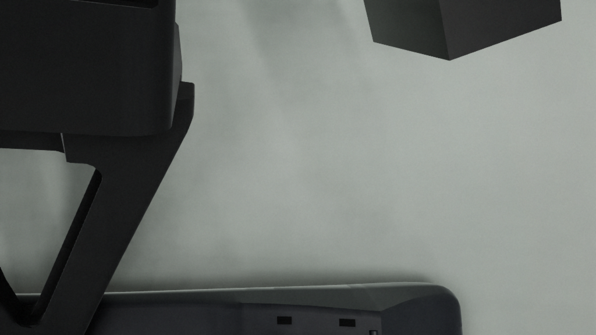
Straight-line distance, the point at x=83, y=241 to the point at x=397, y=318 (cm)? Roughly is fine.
Straight line: 8 centimeters.
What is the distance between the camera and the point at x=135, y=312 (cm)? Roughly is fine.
Its depth is about 12 centimeters.
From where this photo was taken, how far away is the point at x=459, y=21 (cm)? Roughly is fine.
It's about 9 centimeters away.
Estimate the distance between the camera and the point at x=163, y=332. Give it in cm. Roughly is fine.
Around 12 centimeters.
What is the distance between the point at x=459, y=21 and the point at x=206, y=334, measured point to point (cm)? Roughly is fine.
About 10 centimeters apart.
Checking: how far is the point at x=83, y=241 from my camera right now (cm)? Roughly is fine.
Its depth is about 10 centimeters.
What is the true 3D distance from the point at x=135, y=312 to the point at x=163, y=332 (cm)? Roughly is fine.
About 1 centimeter, straight-line.
